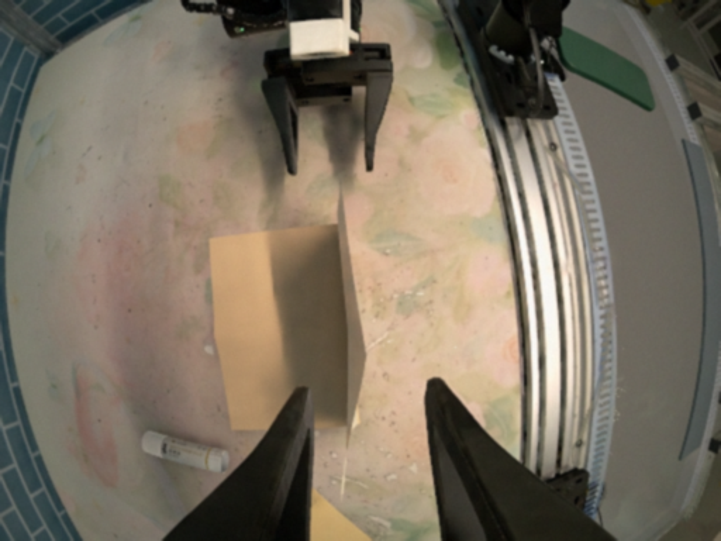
[INFO] distance from fingertips to the brown folded paper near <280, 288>: 19.3 centimeters.
[INFO] measured fingertip distance to the white glue stick near <218, 459>: 25.0 centimeters.
[INFO] point <137, 144> left/right of gripper: Left.
[INFO] point <487, 7> forward offset from the jaw tips along the gripper's pointing direction: 33.7 centimeters.
[INFO] Hand cam up/down from the tool axis for point <137, 144>: Up.
[INFO] in-hand camera vertical offset from the gripper's centerline to point <487, 7>: 22.7 centimeters up.
[INFO] gripper lateral delta to point <230, 378>: 12.5 centimeters to the left.
[INFO] point <487, 7> side relative to gripper (left/right): Right.
